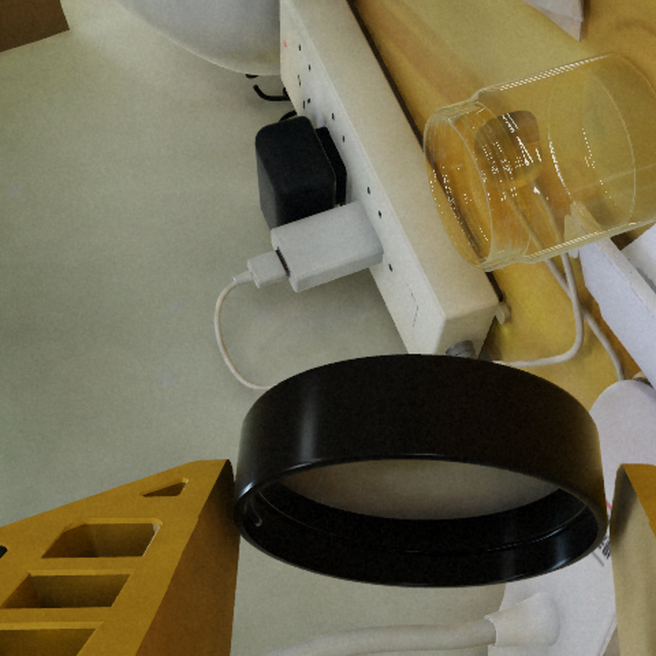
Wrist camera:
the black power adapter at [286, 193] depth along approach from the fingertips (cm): 31.1
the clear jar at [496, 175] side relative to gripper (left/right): right
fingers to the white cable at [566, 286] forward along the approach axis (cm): 19.8
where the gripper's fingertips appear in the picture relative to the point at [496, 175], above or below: below
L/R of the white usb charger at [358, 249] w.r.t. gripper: left
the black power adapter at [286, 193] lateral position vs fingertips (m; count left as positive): 0.063
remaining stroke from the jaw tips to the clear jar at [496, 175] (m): 0.127
